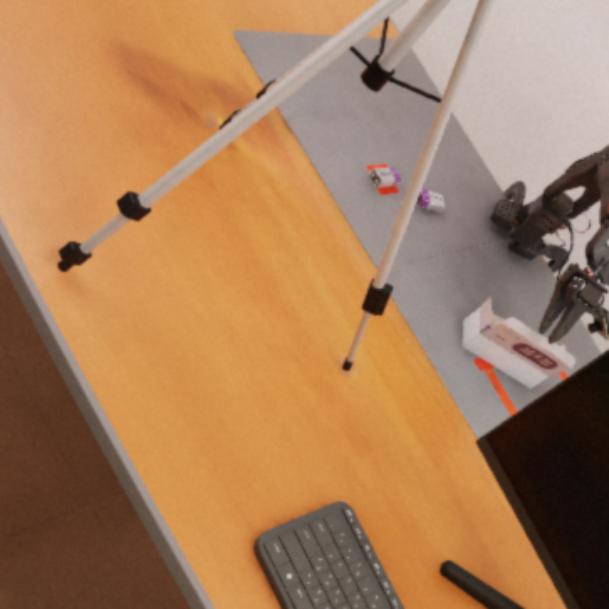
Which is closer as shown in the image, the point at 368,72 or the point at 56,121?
the point at 368,72

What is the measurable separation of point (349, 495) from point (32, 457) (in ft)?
2.73

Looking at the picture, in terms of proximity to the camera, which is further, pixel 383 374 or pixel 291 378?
pixel 383 374

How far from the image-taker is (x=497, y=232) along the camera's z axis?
4.554ft

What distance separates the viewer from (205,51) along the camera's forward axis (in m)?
1.21

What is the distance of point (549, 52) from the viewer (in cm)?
153.3

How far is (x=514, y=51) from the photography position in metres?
1.58

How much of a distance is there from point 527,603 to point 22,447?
96.7cm

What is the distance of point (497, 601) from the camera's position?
0.93 meters

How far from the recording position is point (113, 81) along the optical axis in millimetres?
1082

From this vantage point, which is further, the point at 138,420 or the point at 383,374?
the point at 383,374

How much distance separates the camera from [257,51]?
1276mm

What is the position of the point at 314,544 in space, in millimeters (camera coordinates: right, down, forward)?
(9, 241, 844)

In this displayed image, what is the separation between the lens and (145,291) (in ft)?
3.06

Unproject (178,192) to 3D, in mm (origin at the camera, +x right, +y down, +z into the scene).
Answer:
(-140, -125, 1041)

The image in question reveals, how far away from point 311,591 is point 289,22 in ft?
2.91

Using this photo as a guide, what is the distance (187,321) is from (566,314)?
483 mm

